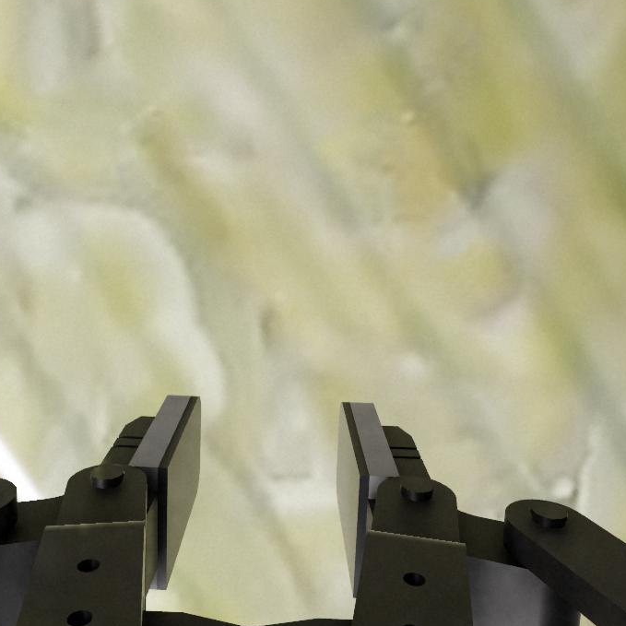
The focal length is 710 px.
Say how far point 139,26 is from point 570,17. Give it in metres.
I get 0.135 metres.
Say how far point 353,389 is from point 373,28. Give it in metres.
I get 0.119 metres.
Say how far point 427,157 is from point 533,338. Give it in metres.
I get 0.070 metres.
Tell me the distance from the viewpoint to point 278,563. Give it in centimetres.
26.3 centimetres.
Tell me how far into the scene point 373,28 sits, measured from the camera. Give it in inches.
Somewhere near 8.6 inches.
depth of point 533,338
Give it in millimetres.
Depth: 241 millimetres.
